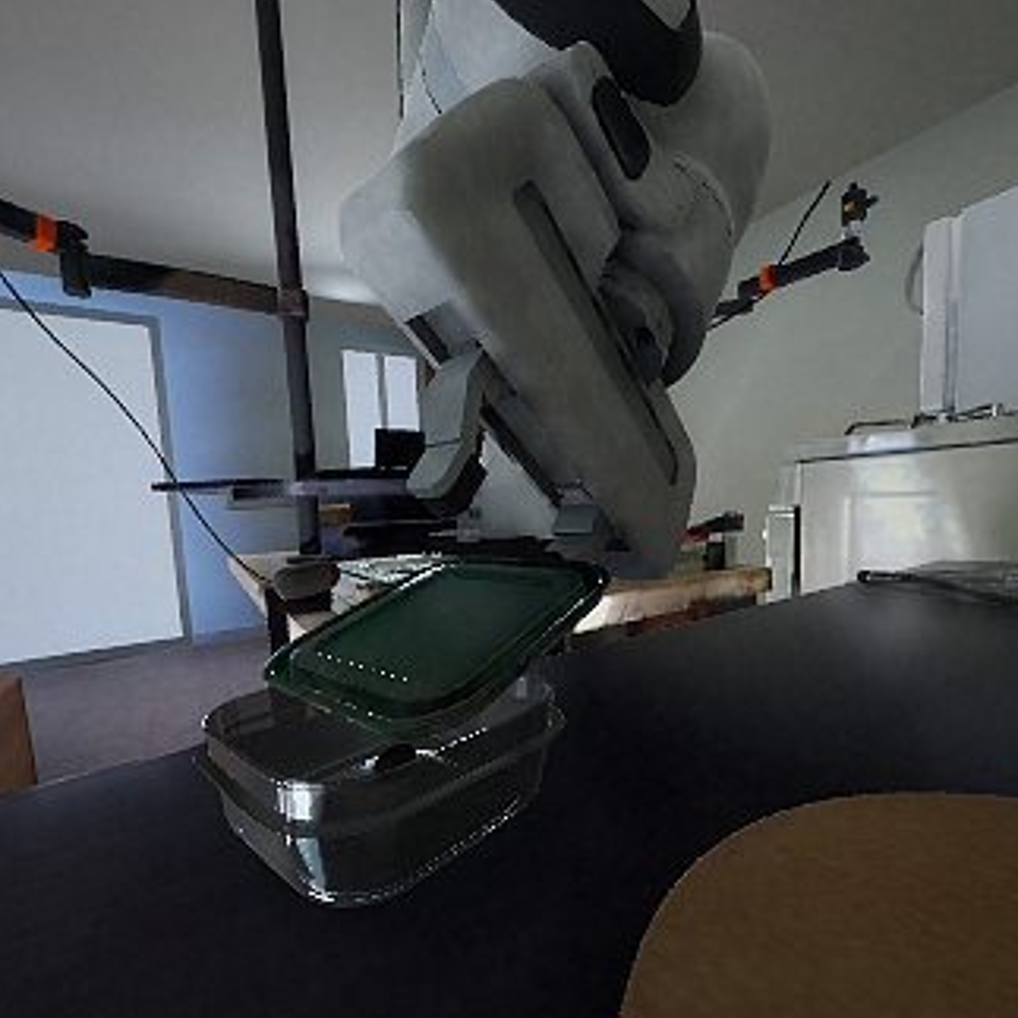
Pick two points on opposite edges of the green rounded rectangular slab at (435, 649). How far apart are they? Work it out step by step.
Actual span ≈ 9.6 cm
Edge pixels: (325, 712), (592, 561)
Span in the image = sqrt((592 - 325)^2 + (712 - 561)^2) = 307 px
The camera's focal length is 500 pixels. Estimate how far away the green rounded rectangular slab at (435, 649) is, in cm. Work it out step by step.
Depth = focal length * actual span / span in the image = 500 * 9.6 / 307 = 15.6 cm
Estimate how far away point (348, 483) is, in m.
0.697
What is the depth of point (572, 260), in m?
0.181
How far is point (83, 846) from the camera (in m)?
0.140
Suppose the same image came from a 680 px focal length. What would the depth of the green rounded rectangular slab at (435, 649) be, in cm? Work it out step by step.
Depth = focal length * actual span / span in the image = 680 * 9.6 / 307 = 21.3 cm
